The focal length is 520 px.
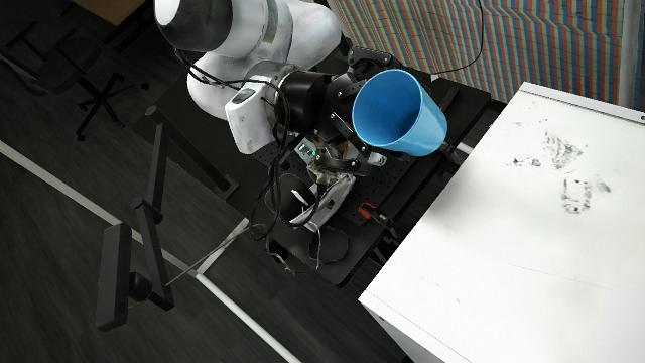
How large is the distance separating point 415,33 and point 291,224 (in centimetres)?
177.4

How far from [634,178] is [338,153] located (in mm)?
292

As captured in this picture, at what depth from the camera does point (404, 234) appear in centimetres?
220.6

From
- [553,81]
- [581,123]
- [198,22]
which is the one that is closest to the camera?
[581,123]

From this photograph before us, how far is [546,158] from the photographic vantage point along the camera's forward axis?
1.738ft

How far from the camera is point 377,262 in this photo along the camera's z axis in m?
2.044

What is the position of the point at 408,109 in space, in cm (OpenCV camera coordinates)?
(9.4, -7.9, 57.0)

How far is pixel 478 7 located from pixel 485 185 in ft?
4.981

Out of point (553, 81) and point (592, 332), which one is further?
point (553, 81)

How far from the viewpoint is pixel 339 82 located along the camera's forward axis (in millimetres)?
588

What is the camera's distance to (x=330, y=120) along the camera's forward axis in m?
0.578

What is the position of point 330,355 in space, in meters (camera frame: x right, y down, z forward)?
(0.029, 0.676, 2.033)

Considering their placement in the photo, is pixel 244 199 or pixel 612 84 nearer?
pixel 244 199

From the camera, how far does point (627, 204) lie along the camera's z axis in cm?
47.1

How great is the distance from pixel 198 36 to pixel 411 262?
0.344 m

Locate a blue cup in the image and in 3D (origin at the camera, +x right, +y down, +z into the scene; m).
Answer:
[394, 94], at (0.075, -0.091, 0.544)

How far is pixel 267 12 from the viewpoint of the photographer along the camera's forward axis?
0.645m

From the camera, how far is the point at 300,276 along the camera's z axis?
7.555ft
